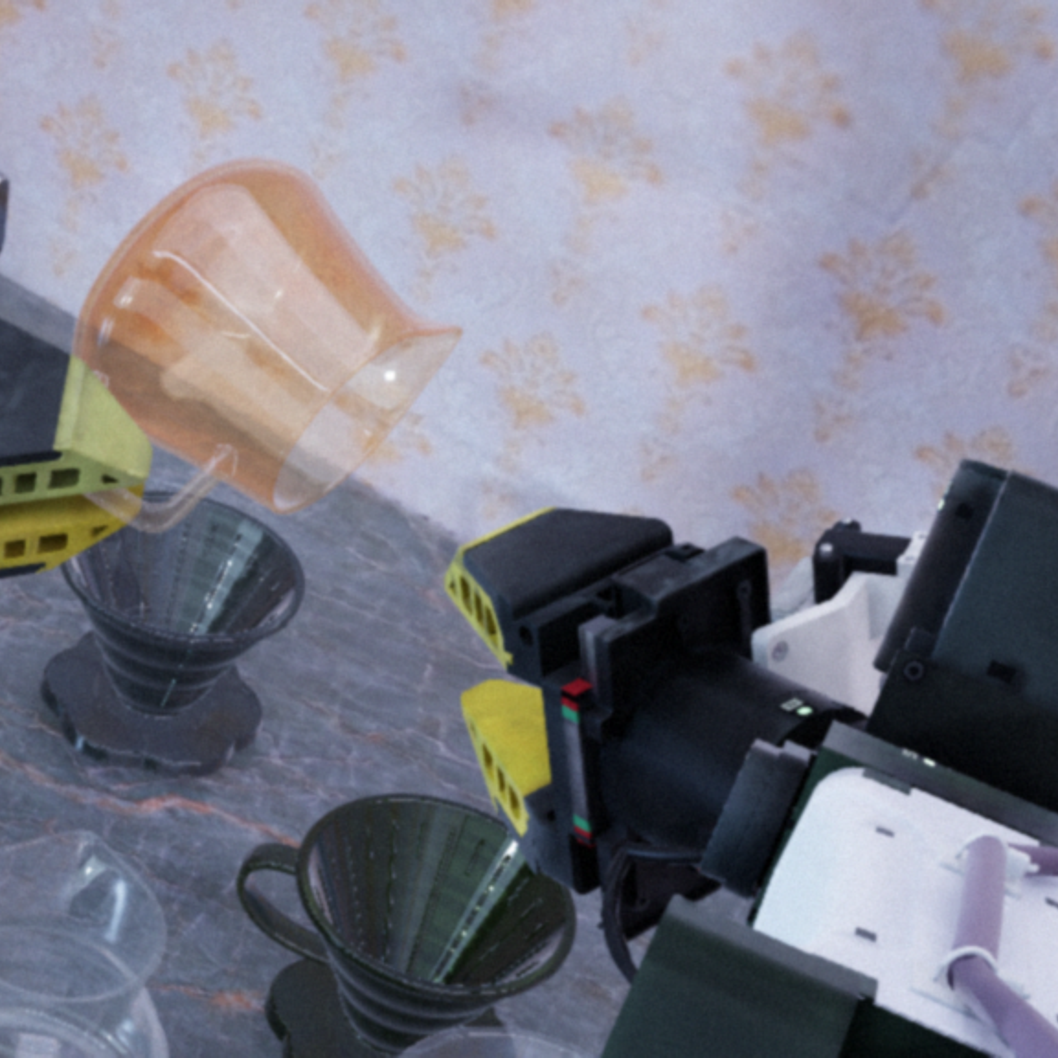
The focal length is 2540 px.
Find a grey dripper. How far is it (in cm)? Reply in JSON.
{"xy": [217, 562], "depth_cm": 111.3}
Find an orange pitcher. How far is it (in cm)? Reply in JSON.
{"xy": [179, 327], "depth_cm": 76.9}
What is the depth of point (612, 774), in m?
0.69
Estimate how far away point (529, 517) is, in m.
0.74
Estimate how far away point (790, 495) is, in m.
1.17
